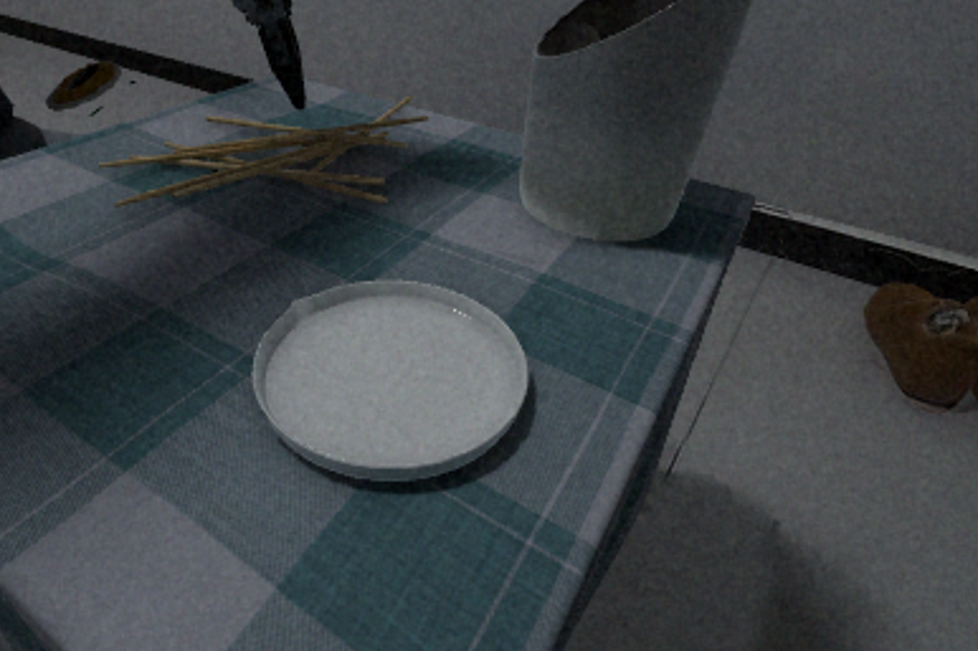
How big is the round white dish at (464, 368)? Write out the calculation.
Physical span ≈ 12.2 cm
Opposite edges: (254, 381), (527, 381)
Apparent span = 527 - 254 = 273 px
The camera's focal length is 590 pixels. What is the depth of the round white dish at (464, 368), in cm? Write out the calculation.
Depth = focal length × physical span / apparent span = 590 × 12.2 / 273 = 26.4 cm
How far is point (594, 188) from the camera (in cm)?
35.6
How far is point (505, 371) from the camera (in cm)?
27.4
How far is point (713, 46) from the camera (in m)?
0.31
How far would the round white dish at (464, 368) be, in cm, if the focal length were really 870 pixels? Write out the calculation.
Depth = focal length × physical span / apparent span = 870 × 12.2 / 273 = 38.9 cm
